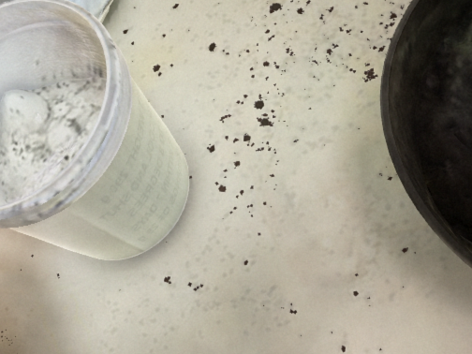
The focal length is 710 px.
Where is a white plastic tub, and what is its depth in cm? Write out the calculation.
Location: (95, 183)
Edge pixels: (23, 233), (88, 11)
Apparent size = sqrt((88 - 23)^2 + (233 - 11)^2) = 231 px
Physical size: about 8.8 cm
Distance from the camera = focal length * physical size / apparent size = 710 * 8.8 / 231 = 27.0 cm
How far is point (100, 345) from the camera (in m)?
0.333
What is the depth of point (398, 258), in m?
0.294
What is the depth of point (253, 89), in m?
0.350
